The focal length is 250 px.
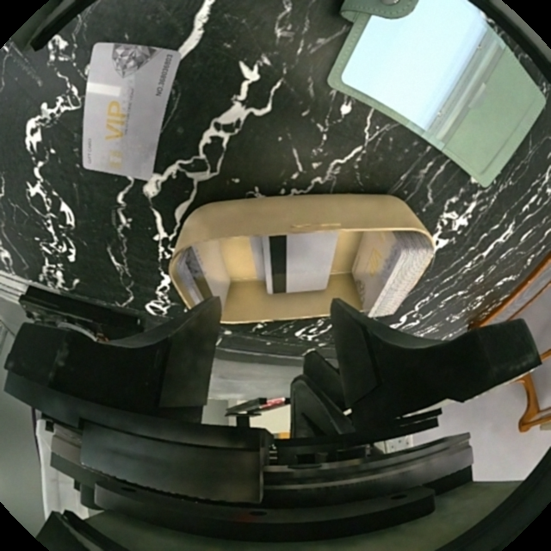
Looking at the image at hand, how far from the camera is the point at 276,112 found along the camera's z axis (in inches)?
4.58

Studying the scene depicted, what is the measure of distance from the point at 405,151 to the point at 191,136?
0.14 metres

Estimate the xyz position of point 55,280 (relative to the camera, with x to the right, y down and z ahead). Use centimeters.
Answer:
(-26.1, 0.6, 20.9)

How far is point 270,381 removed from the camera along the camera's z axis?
58.9cm

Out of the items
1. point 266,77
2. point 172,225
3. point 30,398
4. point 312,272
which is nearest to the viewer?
point 30,398

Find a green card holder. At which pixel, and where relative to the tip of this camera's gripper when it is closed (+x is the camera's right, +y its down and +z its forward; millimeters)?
(409, 52), offset (61, -111, -78)

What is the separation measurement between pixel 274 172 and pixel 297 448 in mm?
148

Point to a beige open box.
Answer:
(254, 294)

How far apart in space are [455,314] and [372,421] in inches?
16.51

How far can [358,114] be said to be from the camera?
117mm

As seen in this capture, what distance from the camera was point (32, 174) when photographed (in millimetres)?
110

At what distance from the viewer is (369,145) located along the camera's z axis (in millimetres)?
134

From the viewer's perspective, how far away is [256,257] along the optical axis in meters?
0.21

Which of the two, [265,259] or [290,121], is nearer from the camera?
[290,121]

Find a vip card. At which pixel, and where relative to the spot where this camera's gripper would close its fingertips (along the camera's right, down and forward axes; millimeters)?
(126, 84), offset (-80, -115, -56)

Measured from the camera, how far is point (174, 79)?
0.09 m

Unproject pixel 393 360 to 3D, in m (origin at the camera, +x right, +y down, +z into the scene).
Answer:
(0.039, 0.028, 0.070)

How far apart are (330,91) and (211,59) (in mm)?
66

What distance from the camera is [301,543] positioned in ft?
0.05

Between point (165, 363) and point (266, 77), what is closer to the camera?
point (165, 363)
